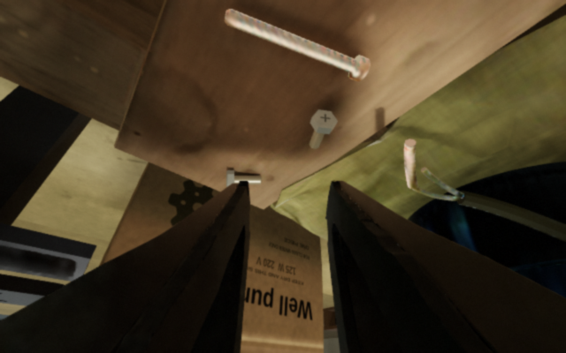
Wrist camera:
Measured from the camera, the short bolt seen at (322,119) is 10.4 cm away.
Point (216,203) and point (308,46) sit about 5.9 cm from each other.
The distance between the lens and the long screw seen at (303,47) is 8.2 cm.
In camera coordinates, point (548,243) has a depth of 10.1 cm.
